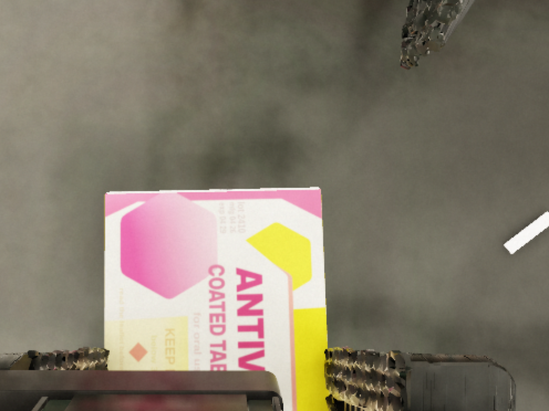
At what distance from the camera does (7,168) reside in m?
0.24

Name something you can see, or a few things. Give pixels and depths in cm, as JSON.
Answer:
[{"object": "white scrap", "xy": [516, 244], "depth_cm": 27.7}]

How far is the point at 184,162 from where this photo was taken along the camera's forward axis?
0.26 meters

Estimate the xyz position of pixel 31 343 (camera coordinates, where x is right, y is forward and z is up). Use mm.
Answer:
(-124, 230, -71)

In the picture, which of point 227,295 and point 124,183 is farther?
point 124,183

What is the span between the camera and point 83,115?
25.2 centimetres

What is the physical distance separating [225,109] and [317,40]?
7.0 cm

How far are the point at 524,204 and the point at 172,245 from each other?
0.22 meters

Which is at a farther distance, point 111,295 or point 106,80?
point 106,80

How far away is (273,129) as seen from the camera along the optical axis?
26.8 centimetres

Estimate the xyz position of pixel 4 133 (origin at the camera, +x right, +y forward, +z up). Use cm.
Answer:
(-14.8, 24.3, 4.0)

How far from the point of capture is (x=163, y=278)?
0.492ft

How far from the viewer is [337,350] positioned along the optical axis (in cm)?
14.1

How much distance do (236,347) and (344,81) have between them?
0.18 m

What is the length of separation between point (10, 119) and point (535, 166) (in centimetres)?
29.9

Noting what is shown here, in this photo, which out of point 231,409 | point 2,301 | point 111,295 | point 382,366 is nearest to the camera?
point 231,409

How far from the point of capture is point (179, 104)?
0.26 metres

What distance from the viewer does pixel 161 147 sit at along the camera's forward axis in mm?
256
